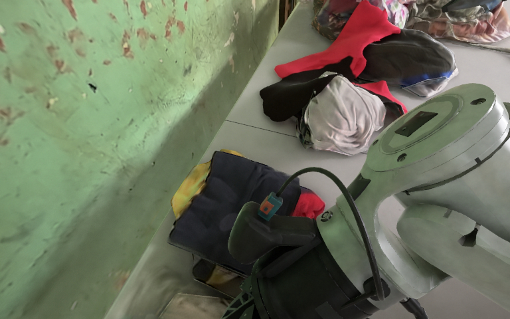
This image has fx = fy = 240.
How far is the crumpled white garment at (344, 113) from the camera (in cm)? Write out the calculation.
Real span ≈ 12.4 cm
Opposite edges: (323, 150), (360, 87)
Span in pixels = √((360 − 323)² + (150 − 87)²) = 73 px
Depth = focal length × real span ÷ span in pixels = 240 × 12.4 ÷ 73 = 40.8 cm
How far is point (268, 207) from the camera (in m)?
0.172
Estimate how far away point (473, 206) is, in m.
0.121
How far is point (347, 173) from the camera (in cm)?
40.7
